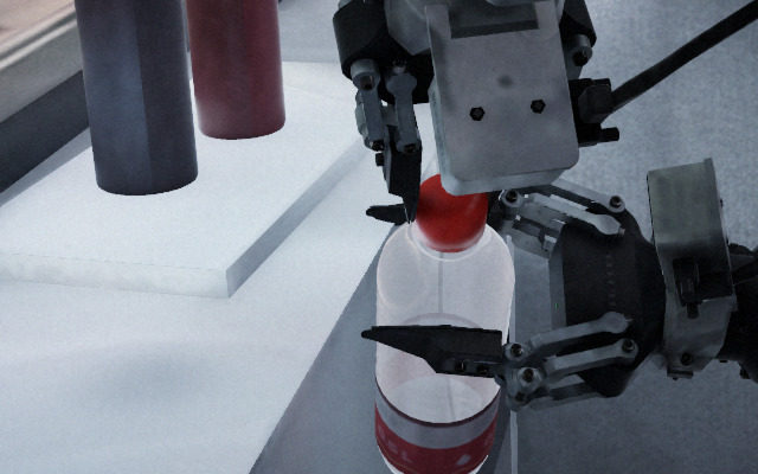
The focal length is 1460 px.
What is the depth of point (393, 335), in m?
0.633
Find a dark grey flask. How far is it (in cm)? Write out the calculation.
Position in the image: (123, 142)
Endpoints: (86, 100), (190, 90)
Size in pixels = sqrt((190 - 86)^2 + (100 - 90)^2) = 104 px
Physical size ≈ 6.9 cm
Depth = focal length * physical size / size in pixels = 1460 * 6.9 / 104 = 96.9 cm
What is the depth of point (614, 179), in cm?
104.2
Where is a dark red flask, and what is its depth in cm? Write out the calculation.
Position in the image: (224, 31)
Endpoints: (192, 71), (281, 65)
Size in pixels = sqrt((281 - 192)^2 + (71 - 65)^2) = 89 px
Physical size ≈ 6.6 cm
Depth = focal length * physical size / size in pixels = 1460 * 6.6 / 89 = 108.3 cm
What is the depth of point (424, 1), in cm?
47.7
